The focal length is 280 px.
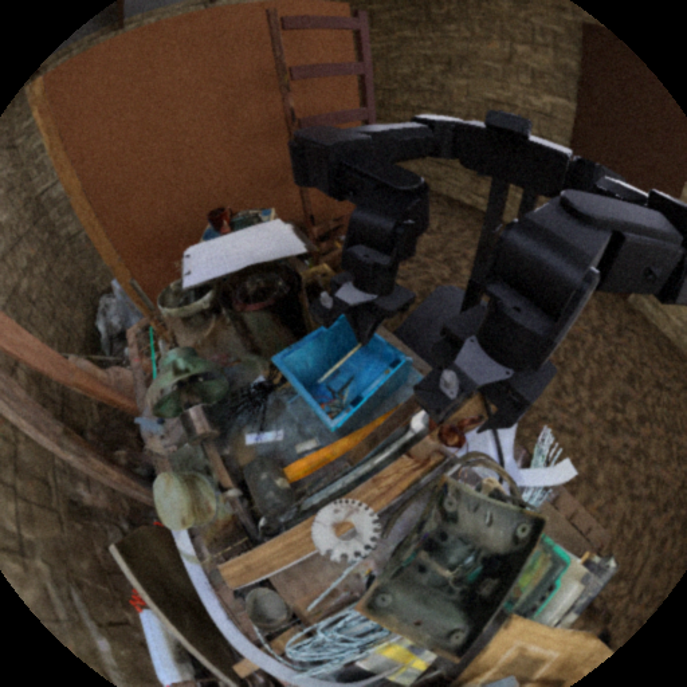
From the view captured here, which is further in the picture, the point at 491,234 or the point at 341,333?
the point at 491,234

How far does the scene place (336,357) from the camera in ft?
1.740

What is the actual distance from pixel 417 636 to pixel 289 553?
18.5cm

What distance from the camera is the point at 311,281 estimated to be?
677mm

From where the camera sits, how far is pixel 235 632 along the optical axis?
0.911ft

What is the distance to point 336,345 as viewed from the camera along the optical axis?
511 mm

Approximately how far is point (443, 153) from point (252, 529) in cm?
87.1

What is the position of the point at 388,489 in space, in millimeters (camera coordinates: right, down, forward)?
(55, 177, 310)

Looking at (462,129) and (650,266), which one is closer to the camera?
(650,266)

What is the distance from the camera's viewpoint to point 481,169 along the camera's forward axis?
1.699 ft

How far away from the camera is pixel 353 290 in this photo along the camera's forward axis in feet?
1.140

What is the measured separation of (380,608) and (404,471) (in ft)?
0.588

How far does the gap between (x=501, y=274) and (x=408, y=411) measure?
236 mm

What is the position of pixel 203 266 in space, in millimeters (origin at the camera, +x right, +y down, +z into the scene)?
(-354, -195, 639)

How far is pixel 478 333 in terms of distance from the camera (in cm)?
21.7

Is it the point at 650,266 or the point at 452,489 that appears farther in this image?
the point at 452,489

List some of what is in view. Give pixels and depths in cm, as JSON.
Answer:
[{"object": "wooden plank", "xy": [409, 463], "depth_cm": 32.7}, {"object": "small grey cylinder", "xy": [269, 604], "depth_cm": 31.4}, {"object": "pale blue cable coil", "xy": [302, 656], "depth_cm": 23.2}]

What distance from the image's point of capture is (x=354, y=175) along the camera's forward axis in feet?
1.117
